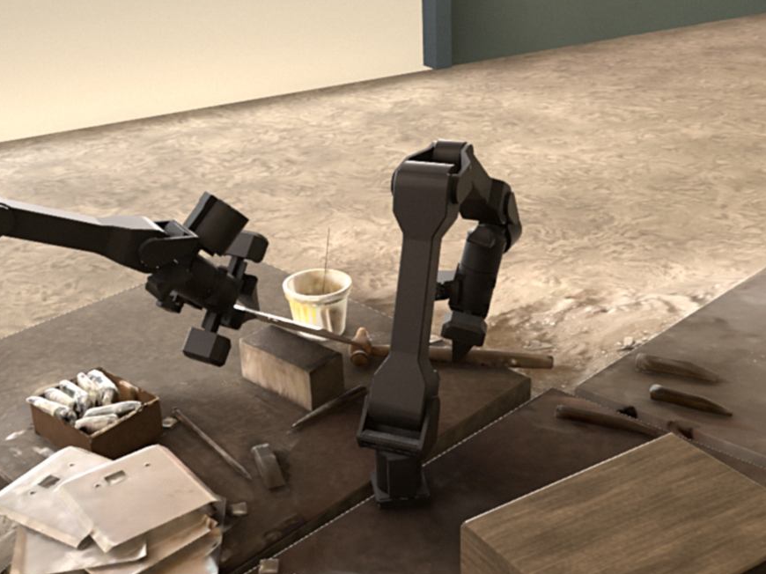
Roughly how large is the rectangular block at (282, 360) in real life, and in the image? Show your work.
Physical size ≈ 17.3 cm
Edges: (240, 339), (344, 391)
Apparent size = sqrt((344 - 240)^2 + (391 - 339)^2) = 116 px
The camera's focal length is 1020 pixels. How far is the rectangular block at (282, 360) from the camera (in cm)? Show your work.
Distance = focal length * physical size / apparent size = 1020 * 17.3 / 116 = 152.1 cm
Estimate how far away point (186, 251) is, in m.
1.25
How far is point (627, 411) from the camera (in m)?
1.42
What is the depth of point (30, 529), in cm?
118.8
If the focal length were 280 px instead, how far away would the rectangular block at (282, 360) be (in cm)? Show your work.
Distance = focal length * physical size / apparent size = 280 * 17.3 / 116 = 41.8 cm
